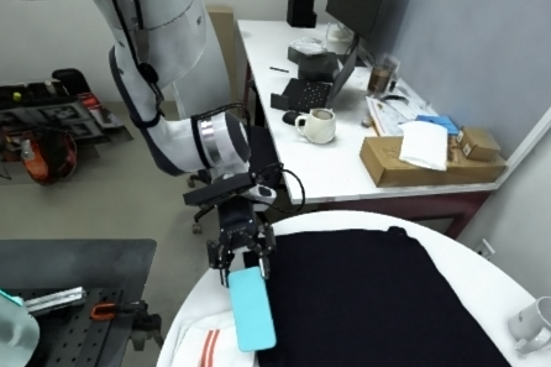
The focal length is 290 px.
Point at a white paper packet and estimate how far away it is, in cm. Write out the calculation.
Location: (421, 147)
Edge pixels: (401, 145), (447, 145)
Span in pixels = 447 - 401 = 46 px
Physical span ~ 15.7 cm
Distance = focal length * physical span / span in pixels = 290 * 15.7 / 46 = 99.0 cm
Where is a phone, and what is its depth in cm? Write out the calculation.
Location: (255, 326)
Edge pixels: (242, 269), (258, 349)
Span in pixels = sqrt((258 - 242)**2 + (349 - 269)**2) = 82 px
Physical span ~ 14.2 cm
Distance = focal length * physical span / span in pixels = 290 * 14.2 / 82 = 50.2 cm
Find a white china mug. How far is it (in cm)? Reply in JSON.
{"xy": [538, 325], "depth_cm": 59.3}
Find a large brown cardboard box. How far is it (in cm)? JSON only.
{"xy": [394, 176], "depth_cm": 92.9}
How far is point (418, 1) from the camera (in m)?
1.346
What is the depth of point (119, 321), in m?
0.573
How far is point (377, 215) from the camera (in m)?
0.874
